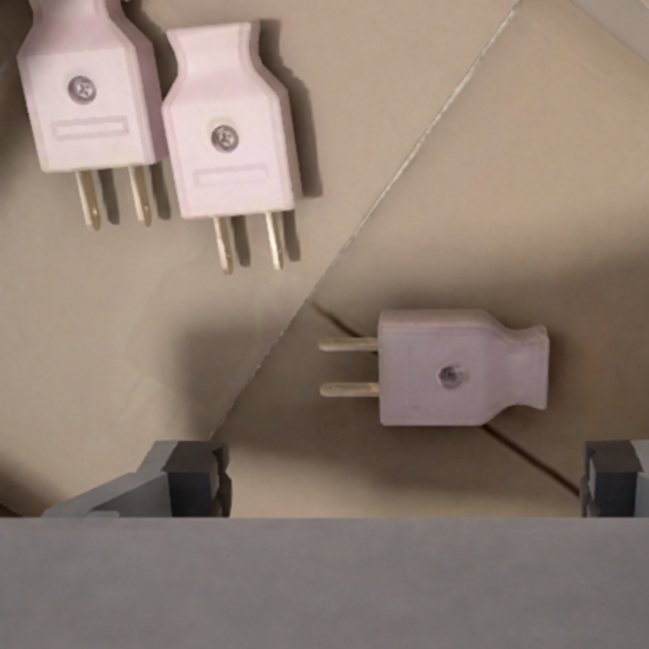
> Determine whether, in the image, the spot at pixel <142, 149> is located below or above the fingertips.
Above.
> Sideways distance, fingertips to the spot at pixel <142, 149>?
6.1 cm to the left.
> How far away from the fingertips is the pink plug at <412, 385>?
About 3.8 cm.
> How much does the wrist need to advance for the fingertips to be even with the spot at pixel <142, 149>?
About 3.5 cm.
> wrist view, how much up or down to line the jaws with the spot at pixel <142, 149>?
6.3 cm up.
